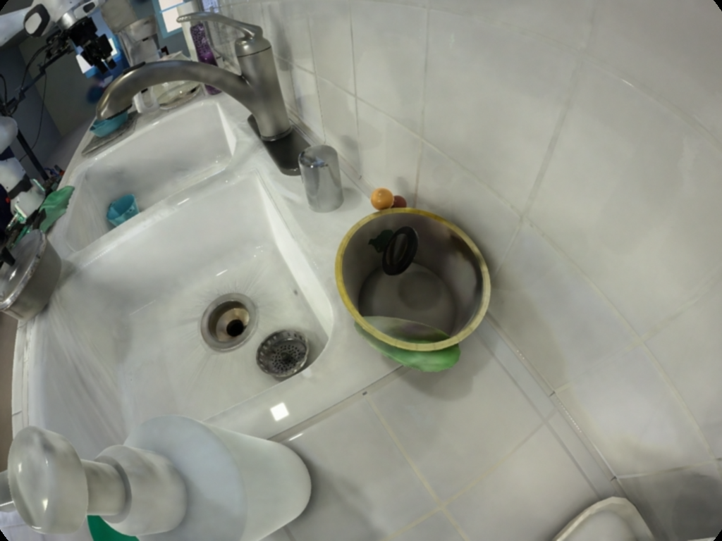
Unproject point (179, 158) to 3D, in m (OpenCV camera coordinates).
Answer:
(-0.514, -0.319, 0.723)

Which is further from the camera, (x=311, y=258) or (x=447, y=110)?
(x=311, y=258)

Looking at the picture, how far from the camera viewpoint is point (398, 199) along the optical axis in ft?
0.963

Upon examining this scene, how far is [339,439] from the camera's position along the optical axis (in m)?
0.214

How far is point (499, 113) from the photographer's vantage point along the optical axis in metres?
0.155

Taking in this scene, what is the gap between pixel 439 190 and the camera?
25.2cm

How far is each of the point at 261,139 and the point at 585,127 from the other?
0.468 m

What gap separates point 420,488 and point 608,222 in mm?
217

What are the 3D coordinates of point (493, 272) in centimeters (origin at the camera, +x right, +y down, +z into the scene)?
(10.9, 0.2, 23.6)

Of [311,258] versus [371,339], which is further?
[311,258]

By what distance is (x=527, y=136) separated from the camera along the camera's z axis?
146 millimetres

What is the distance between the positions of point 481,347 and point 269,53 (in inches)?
17.82

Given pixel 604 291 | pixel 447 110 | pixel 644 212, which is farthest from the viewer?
pixel 447 110

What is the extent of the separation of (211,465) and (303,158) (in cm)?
29.2

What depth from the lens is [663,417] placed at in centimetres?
11.0

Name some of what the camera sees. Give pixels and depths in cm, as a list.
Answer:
- yellow container [425, 292]: 28.1 cm
- sink strainer [283, 351]: 44.7 cm
- metal pot lid [16, 262]: 26.0 cm
- faucet [252, 94]: 37.9 cm
- white soap bottle [254, 501]: 9.5 cm

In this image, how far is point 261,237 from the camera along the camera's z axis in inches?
22.16

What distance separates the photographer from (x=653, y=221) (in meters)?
0.096
